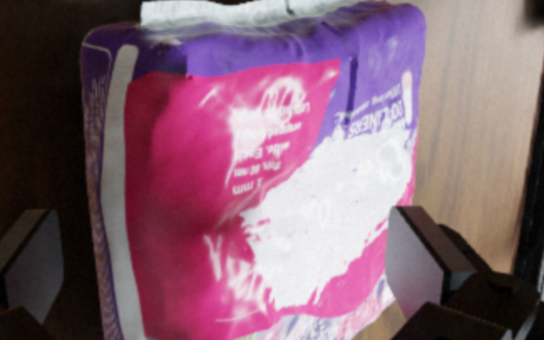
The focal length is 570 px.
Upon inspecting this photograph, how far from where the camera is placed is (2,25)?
0.149 metres

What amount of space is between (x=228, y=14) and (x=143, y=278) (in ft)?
0.250

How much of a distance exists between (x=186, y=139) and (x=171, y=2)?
0.120ft

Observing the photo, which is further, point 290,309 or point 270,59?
point 290,309

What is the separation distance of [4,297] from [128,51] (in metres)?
0.060

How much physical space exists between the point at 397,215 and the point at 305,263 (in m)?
0.041

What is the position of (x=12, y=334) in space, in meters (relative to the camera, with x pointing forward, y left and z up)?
(0.080, 0.038, -0.024)

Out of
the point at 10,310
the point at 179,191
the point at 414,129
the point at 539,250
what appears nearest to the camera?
the point at 10,310

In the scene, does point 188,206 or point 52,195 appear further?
point 52,195

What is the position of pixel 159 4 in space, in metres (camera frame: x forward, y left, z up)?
(0.138, 0.027, 0.040)

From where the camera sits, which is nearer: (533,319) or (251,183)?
(533,319)

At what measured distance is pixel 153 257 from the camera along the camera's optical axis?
143mm

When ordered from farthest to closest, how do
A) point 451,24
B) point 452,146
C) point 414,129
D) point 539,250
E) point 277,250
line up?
point 539,250, point 452,146, point 451,24, point 414,129, point 277,250

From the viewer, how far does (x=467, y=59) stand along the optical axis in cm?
34.6

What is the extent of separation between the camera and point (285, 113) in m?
0.146

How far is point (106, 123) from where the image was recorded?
5.33 inches

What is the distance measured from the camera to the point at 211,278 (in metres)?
0.146

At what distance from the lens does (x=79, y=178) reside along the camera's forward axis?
0.582 feet

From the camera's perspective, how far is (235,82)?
134 millimetres

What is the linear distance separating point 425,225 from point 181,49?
6.8cm

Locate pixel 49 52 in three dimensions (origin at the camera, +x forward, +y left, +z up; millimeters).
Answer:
(161, 64, 34)

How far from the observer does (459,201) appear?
38.5 cm

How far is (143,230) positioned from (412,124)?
4.52 inches
